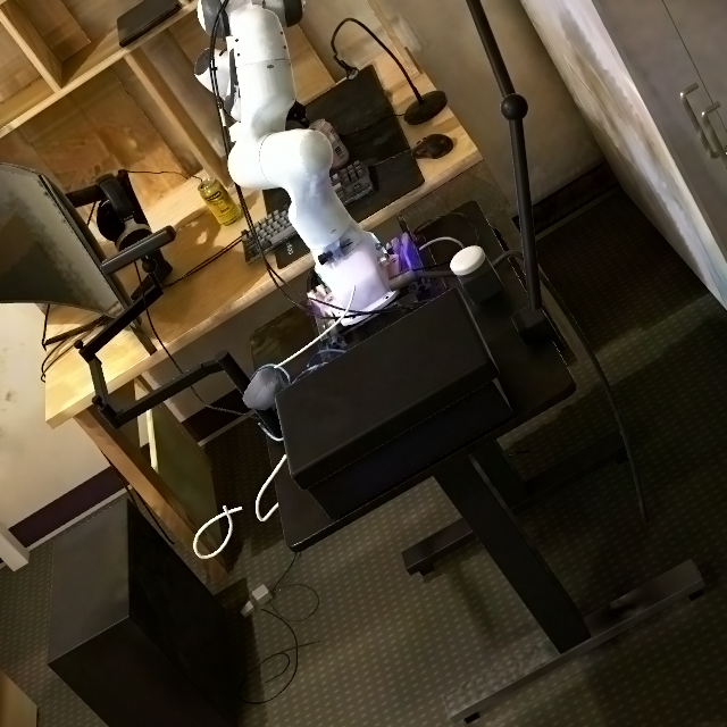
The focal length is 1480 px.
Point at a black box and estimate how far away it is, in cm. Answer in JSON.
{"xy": [446, 356], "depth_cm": 262.3}
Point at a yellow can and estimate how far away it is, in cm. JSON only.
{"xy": [207, 191], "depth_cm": 377.6}
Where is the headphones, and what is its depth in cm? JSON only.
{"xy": [122, 231], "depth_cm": 367.7}
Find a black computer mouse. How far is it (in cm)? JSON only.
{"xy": [420, 149], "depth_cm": 350.7}
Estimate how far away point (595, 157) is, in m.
4.427
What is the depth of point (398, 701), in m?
3.331
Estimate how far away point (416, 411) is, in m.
2.576
